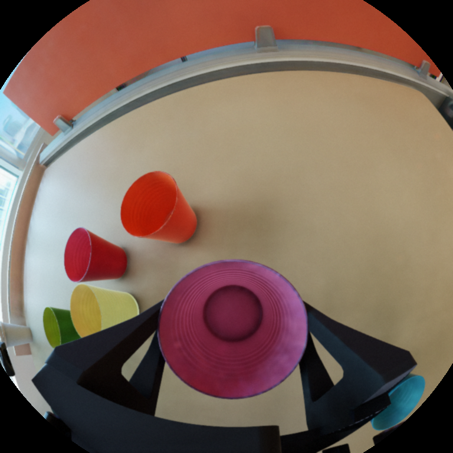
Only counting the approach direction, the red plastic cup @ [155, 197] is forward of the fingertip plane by 14.3 cm.
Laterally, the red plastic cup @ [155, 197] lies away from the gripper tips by 10.4 cm left.
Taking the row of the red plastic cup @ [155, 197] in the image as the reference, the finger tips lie below it.
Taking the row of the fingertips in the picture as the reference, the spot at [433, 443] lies below it.
